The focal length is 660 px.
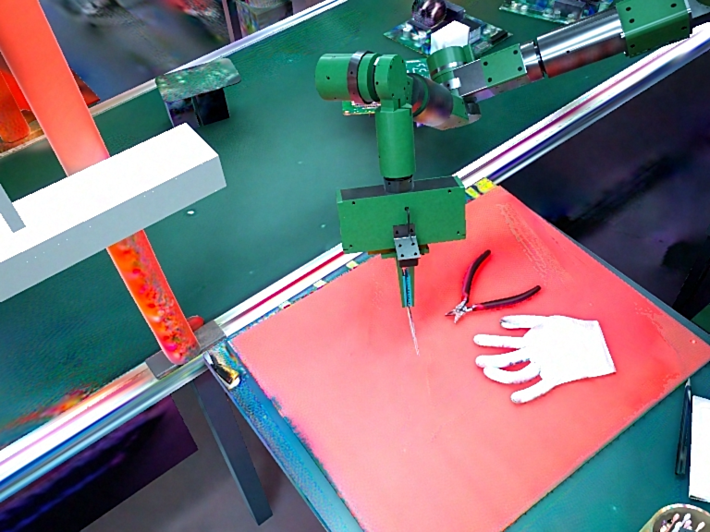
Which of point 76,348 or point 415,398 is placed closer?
point 415,398

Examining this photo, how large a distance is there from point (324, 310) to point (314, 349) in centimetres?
6.9

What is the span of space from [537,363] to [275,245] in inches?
17.58

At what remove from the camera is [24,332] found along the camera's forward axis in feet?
3.22

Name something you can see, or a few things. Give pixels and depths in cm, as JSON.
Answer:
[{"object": "white glove", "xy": [551, 347], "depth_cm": 89.8}, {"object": "black pen", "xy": [683, 423], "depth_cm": 82.2}]

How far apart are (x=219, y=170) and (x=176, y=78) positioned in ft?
2.98

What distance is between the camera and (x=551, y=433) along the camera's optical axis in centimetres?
82.8

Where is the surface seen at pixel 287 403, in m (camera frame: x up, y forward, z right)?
(-0.181, 0.876, -0.089)

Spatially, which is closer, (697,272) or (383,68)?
(383,68)

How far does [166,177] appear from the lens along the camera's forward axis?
1.325ft

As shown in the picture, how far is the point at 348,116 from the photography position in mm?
1285

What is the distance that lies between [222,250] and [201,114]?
1.120 ft

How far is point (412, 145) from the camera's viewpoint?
77.5 cm

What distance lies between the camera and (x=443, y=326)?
944 millimetres

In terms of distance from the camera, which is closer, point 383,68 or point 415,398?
point 383,68

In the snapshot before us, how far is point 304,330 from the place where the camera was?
95.2 centimetres

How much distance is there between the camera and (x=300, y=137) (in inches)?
49.26

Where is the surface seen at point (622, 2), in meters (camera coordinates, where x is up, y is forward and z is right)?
(0.375, 0.942, 0.381)
